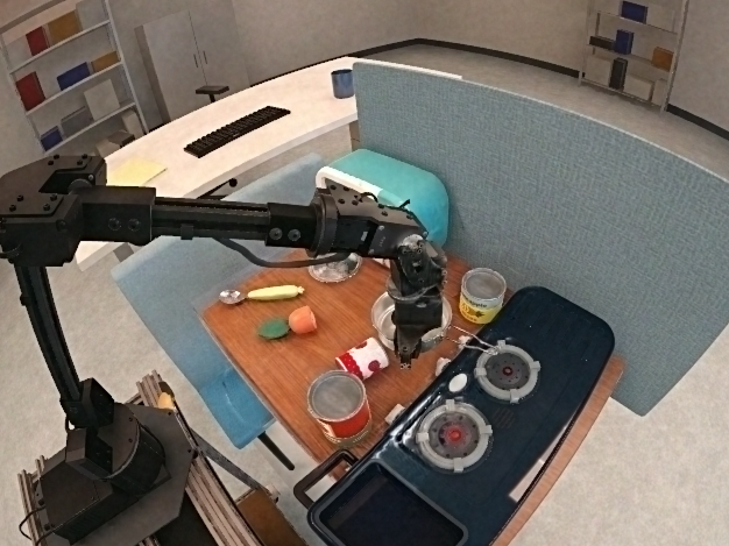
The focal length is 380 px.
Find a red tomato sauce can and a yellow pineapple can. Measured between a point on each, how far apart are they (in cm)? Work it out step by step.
Red tomato sauce can: at (344, 410), depth ≈ 40.6 cm
Yellow pineapple can: at (482, 297), depth ≈ 54.1 cm
Gap in the image plane ≈ 22.1 cm
Depth gap = 54.1 − 40.6 = 13.5 cm
Total distance = √(gap in the image plane² + depth gap²) = √(22.1² + 13.5²) = 25.9 cm
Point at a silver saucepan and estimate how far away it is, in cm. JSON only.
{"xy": [426, 344], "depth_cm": 43.7}
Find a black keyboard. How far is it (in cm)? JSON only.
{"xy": [239, 126], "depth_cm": 110.1}
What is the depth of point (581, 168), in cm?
41.1
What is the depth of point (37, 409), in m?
1.194
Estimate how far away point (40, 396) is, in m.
1.241
